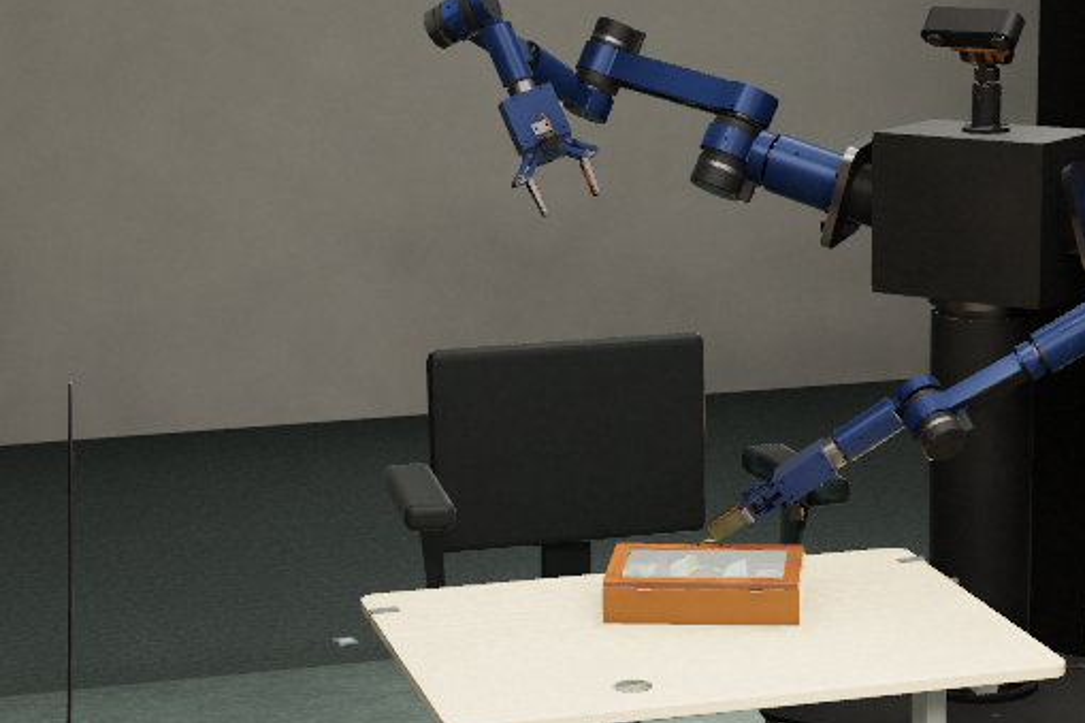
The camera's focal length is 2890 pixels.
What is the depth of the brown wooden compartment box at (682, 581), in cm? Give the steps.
Real span ≈ 26.7 cm
Edges: (603, 581), (805, 583)
Apparent span = √((805 - 603)² + (583 - 581)²) = 202 px
Distance = focal length × real span / apparent span = 2890 × 26.7 / 202 = 382.0 cm
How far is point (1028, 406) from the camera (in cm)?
437.5
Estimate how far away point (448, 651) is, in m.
3.72
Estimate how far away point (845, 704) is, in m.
4.46
